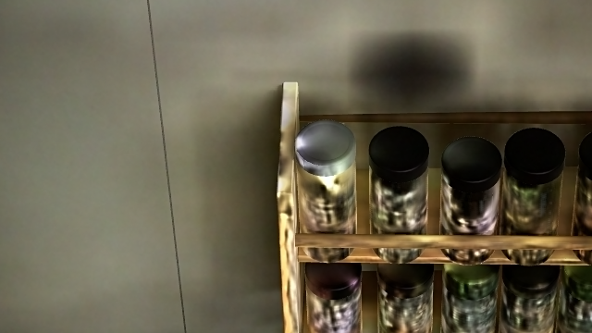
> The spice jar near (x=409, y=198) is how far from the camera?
I'd say 161 centimetres.
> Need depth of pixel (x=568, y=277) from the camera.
The camera is 169 centimetres from pixel (x=568, y=277).
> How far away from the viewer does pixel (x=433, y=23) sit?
It's roughly 161 centimetres from the lens.
